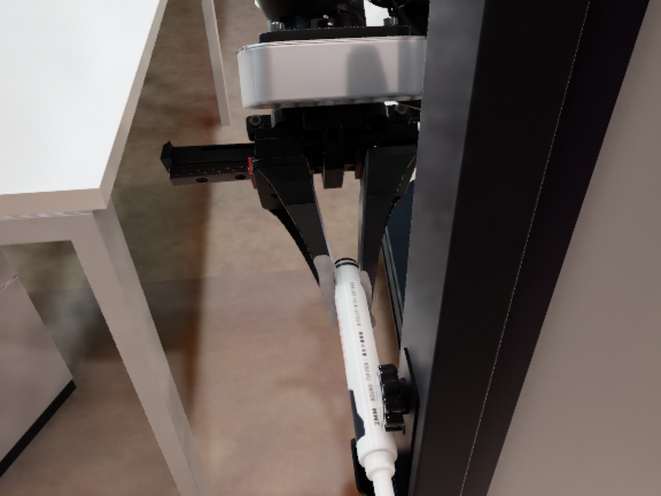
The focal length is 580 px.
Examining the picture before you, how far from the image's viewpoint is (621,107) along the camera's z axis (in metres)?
0.128

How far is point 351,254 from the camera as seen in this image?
1.556 m

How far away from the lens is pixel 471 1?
0.352 ft

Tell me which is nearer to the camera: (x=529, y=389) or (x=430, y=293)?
(x=430, y=293)

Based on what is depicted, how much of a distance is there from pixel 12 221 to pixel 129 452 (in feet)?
2.403

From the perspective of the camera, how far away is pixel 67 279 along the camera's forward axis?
1.506 meters

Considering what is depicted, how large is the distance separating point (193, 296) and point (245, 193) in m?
0.430

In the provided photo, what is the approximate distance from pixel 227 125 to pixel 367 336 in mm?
1900

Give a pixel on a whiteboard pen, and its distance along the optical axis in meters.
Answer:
[357,345], 0.250 meters

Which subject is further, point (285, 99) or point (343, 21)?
point (343, 21)

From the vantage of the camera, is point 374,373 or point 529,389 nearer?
point 529,389

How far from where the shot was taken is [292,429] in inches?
46.23

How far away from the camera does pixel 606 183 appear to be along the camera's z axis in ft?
0.467

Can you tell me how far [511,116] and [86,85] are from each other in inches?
27.08

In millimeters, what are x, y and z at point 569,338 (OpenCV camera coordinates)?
(79, 30, 184)

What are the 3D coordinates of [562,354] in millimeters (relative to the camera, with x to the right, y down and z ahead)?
(79, 36, 190)

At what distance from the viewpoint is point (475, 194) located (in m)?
0.126

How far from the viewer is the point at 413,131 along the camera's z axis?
297 mm
